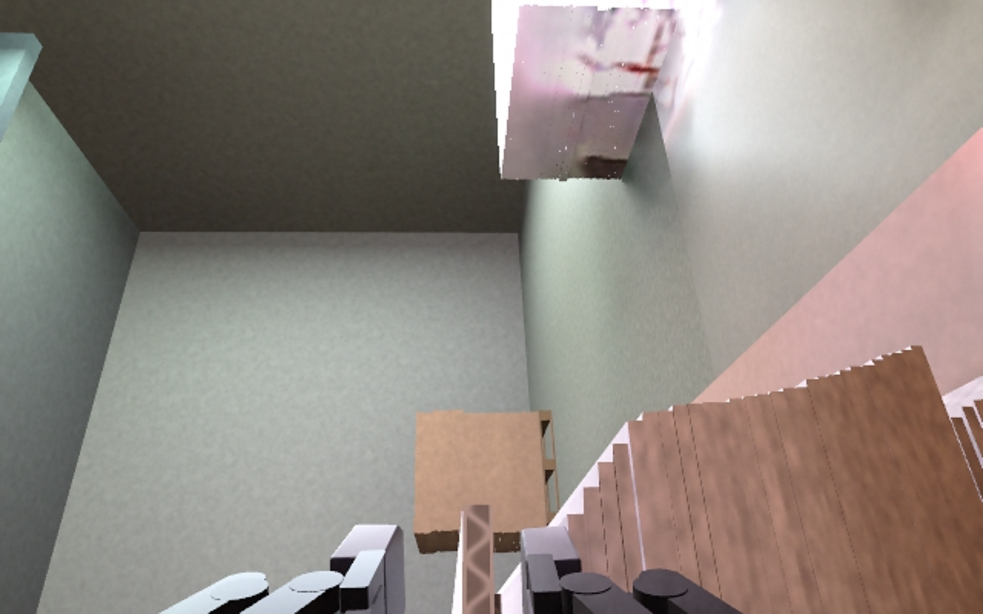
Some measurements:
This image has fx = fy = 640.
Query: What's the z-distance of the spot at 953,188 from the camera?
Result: Close to 279 mm.
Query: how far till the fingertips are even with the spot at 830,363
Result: Approximately 252 mm.
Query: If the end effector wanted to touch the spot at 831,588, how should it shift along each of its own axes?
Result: About 96 mm to the right, 26 mm down and 55 mm forward.
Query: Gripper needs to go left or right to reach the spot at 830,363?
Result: The answer is right.
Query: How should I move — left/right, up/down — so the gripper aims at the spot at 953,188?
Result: 206 mm to the right and 105 mm up, roughly.
